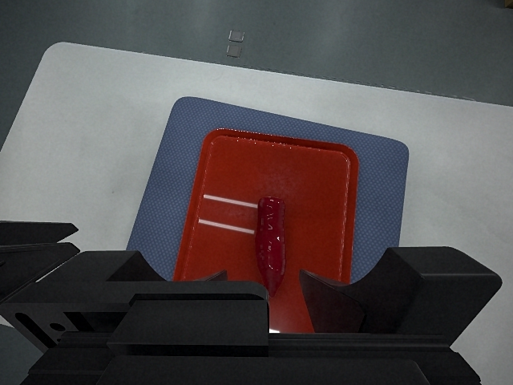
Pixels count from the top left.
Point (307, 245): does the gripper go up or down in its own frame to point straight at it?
down
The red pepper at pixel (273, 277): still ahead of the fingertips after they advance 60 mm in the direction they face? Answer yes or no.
no
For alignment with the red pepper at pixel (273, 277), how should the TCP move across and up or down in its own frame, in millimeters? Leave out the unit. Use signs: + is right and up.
(14, -39)
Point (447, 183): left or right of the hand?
right
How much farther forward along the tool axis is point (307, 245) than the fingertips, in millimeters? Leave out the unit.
76
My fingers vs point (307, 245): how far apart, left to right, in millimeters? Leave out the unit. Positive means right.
66
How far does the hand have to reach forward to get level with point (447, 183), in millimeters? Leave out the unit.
182
